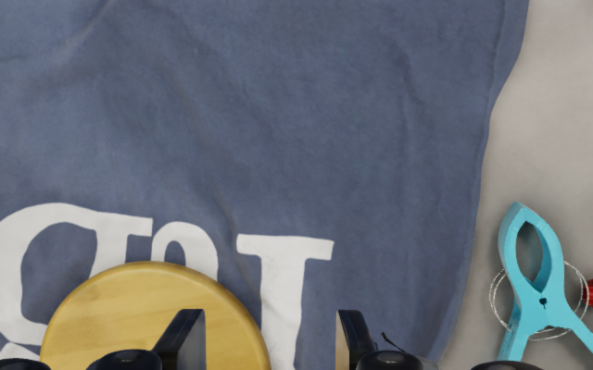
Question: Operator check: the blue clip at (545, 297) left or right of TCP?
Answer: Right

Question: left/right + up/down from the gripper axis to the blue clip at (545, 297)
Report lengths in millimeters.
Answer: Right: 158 millimeters, down: 38 millimeters

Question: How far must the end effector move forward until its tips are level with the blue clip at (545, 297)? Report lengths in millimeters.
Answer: 206 millimeters

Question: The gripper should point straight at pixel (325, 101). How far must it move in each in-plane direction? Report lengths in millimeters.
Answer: Right: 25 millimeters, up: 82 millimeters

